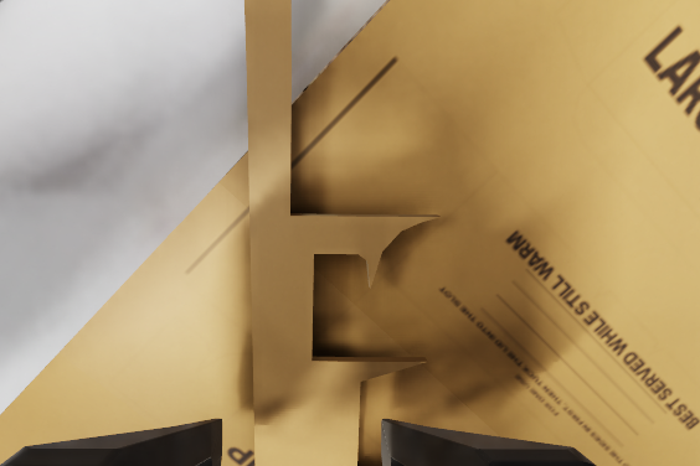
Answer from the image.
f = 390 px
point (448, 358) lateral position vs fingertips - Right 0.055 metres
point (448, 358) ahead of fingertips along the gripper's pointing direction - 0.012 metres
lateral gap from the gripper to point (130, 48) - Left 0.068 metres
